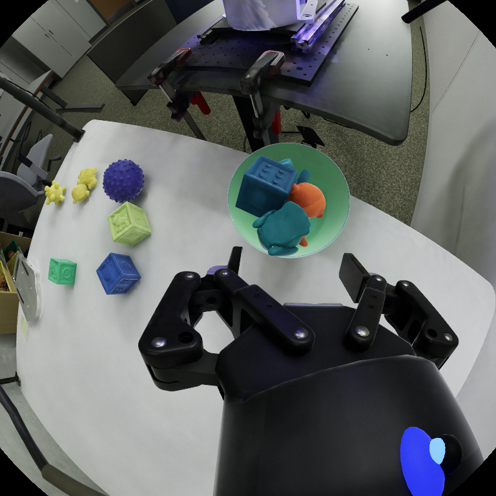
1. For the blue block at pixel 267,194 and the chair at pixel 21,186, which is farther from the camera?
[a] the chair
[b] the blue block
[a]
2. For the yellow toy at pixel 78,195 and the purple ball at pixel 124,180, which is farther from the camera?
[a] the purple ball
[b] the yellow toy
[b]
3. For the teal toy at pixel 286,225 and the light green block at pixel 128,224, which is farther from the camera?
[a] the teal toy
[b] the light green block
[b]
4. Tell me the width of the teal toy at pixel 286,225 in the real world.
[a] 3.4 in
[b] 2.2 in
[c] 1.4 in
[b]
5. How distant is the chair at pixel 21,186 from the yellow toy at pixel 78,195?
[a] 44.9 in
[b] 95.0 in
[a]
